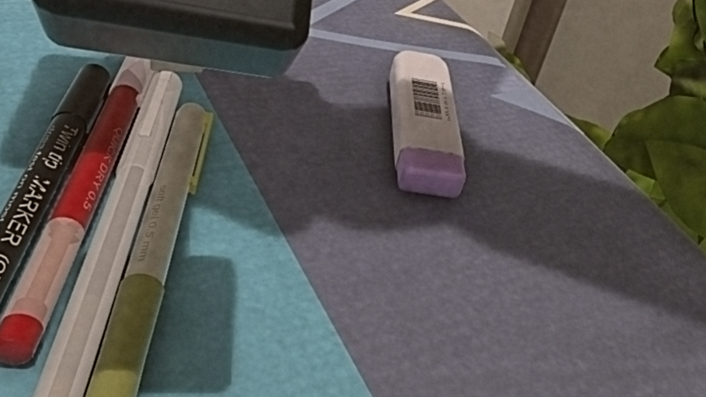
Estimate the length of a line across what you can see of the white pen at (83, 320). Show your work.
True size ≈ 1.0 cm
Endpoints: (64, 313), (104, 328)
Size in the image = sqrt((104 - 64)^2 + (328 - 313)^2) = 43 px
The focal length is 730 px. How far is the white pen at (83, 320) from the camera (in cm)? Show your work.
Depth = focal length * true size / size in the image = 730 * 1.0 / 43 = 17.0 cm
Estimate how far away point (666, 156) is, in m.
0.39
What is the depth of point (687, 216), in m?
0.37
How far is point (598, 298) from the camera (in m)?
0.25
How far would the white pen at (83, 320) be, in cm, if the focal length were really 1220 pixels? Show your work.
Depth = focal length * true size / size in the image = 1220 * 1.0 / 43 = 28.4 cm
